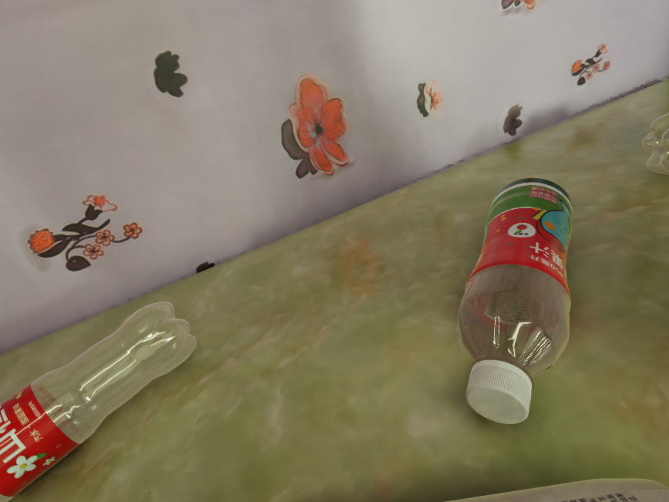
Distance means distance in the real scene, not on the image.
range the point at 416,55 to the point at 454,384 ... 39.8 centimetres
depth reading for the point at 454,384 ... 24.9 centimetres
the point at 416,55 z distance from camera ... 47.0 centimetres
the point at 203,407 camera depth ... 28.4 centimetres
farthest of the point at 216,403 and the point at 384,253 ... the point at 384,253
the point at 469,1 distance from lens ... 46.6 centimetres
